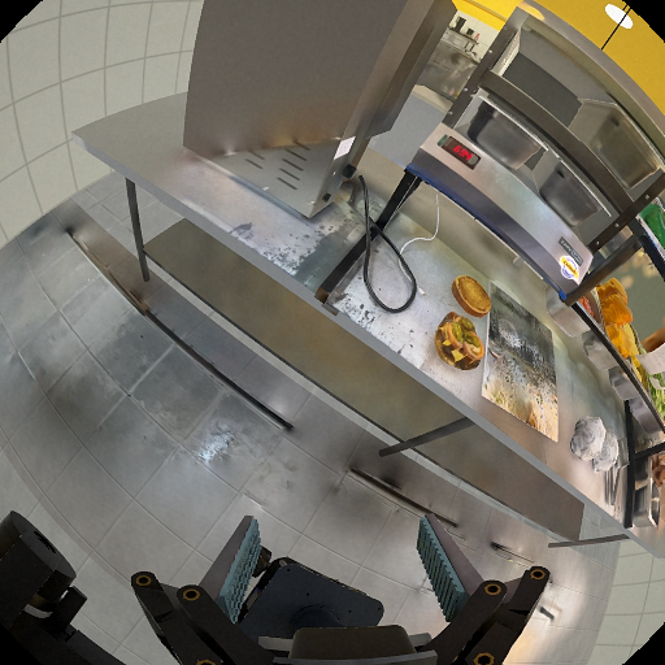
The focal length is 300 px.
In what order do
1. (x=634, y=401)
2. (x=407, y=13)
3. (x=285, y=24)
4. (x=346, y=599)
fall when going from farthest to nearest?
(x=346, y=599) → (x=634, y=401) → (x=285, y=24) → (x=407, y=13)

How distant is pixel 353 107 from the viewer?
428mm

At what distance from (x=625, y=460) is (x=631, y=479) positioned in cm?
13.3

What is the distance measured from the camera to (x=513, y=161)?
483mm

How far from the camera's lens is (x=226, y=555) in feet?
0.332

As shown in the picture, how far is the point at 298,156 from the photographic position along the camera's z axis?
550mm

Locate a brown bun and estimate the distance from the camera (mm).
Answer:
(472, 294), 725 mm

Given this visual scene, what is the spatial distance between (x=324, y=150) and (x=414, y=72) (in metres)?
0.325

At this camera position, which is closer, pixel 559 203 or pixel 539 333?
pixel 559 203

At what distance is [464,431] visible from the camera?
4.490ft

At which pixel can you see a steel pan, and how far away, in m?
(600, 134), 0.308 m

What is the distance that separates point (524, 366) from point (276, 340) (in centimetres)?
95.2

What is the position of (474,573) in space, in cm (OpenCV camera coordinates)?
(5.7, 9.6, 8.5)

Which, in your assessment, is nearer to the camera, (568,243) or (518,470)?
(568,243)

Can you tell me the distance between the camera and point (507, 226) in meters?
0.516

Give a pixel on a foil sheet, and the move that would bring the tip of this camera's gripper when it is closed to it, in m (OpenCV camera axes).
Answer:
(513, 386), offset (0.437, 0.022, 0.491)

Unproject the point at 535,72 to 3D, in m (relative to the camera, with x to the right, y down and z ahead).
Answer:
(0.539, -0.691, 0.461)

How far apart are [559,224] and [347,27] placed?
21.56 inches

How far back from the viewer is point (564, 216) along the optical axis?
0.494 metres

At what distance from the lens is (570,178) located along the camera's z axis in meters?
0.428

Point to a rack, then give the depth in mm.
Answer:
[643,238], 355 mm
